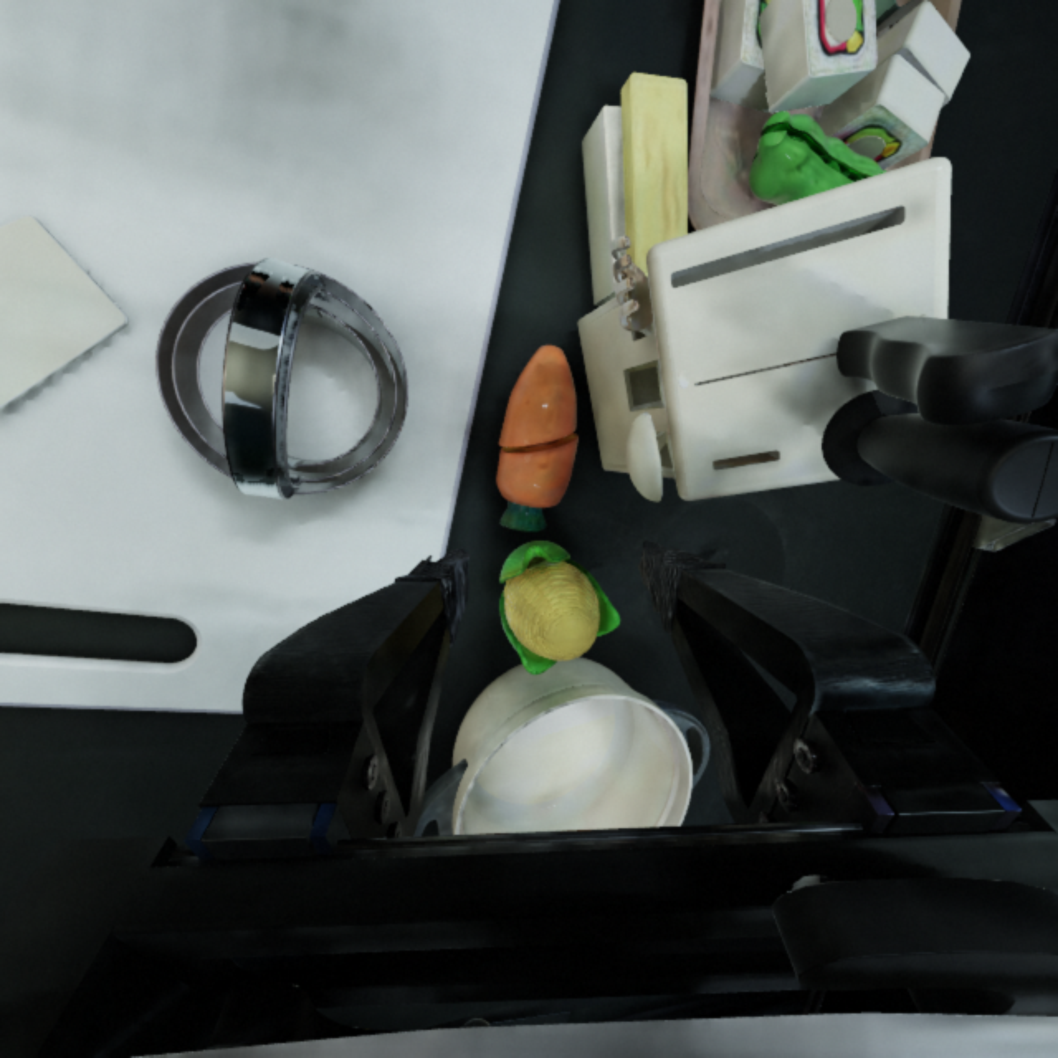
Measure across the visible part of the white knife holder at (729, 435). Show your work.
Physical size ≈ 12.6 cm
Edges: (592, 409), (948, 298)
Apparent size = √((948 − 592)² + (409 − 298)²) = 373 px
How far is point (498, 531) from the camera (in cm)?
22.5
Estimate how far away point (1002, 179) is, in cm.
27.4
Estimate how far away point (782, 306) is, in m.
0.111
